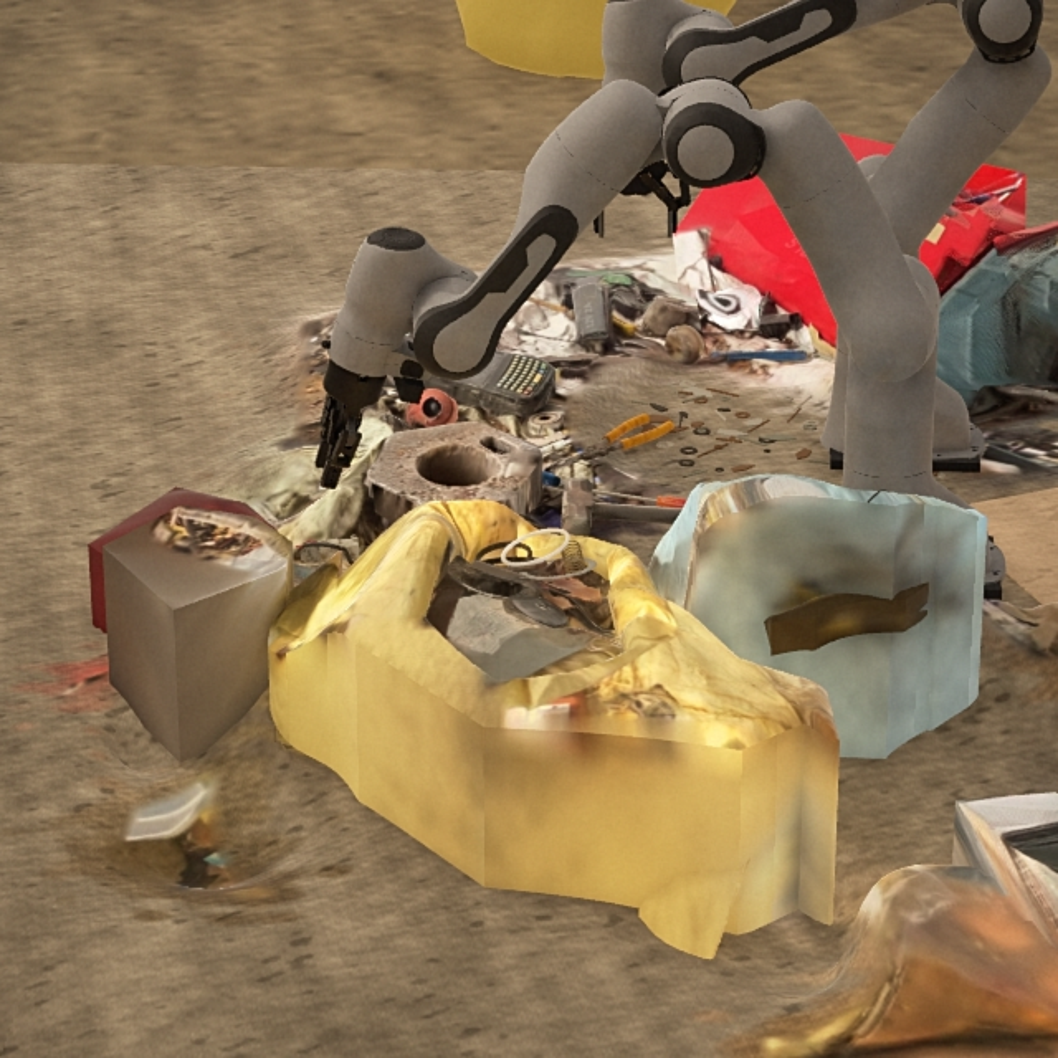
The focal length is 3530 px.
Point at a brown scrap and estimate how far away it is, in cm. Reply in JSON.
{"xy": [817, 632], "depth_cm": 387.1}
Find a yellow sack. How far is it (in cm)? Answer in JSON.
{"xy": [648, 749], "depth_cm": 360.7}
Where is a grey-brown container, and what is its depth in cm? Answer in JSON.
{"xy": [207, 667], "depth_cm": 397.7}
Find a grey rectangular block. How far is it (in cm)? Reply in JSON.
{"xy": [587, 295], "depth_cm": 515.0}
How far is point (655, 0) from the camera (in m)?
4.604
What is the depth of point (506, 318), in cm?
428.4
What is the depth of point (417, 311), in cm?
433.1
